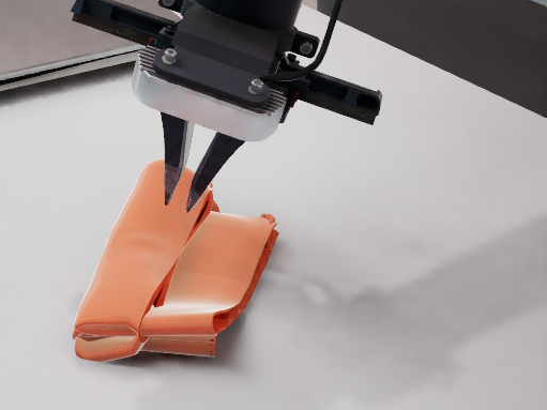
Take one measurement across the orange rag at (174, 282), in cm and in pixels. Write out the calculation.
Actual span ~ 8.1 cm
Edges: (104, 248), (238, 314)
Span in the image = sqrt((238 - 104)**2 + (314 - 248)**2) = 149 px
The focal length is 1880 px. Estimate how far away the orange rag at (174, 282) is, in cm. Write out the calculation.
Distance from the camera = focal length * actual span / span in the image = 1880 * 8.1 / 149 = 102.2 cm
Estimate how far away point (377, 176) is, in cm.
116.4
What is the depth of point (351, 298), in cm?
104.3
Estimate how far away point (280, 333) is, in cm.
101.2
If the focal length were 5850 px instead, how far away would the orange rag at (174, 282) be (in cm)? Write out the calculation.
Distance from the camera = focal length * actual span / span in the image = 5850 * 8.1 / 149 = 318.0 cm
